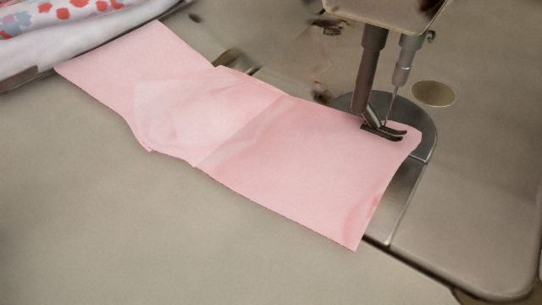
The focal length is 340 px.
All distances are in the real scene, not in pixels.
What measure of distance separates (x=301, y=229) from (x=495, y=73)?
0.177 metres

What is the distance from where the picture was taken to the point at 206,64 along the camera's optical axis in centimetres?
23.5

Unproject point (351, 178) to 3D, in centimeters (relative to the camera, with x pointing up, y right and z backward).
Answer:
(-1.3, 4.0, -16.8)

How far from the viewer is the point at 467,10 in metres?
0.281

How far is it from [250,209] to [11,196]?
12.0 cm

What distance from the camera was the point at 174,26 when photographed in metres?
0.275

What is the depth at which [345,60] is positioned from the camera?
0.238 metres

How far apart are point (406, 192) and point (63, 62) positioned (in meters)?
0.237

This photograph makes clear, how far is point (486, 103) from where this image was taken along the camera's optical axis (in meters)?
0.205

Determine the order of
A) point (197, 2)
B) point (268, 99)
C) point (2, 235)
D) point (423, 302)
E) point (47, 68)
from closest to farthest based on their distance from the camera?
point (423, 302) < point (2, 235) < point (268, 99) < point (47, 68) < point (197, 2)

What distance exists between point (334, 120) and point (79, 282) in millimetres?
148

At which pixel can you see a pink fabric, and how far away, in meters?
[174, 130], 0.191 meters

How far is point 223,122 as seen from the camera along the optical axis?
0.194 metres

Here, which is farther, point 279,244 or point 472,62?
point 472,62

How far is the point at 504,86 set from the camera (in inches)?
8.45

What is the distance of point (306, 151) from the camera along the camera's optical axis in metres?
0.178

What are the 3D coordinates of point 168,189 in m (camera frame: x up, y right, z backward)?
(-0.018, -0.052, -0.169)
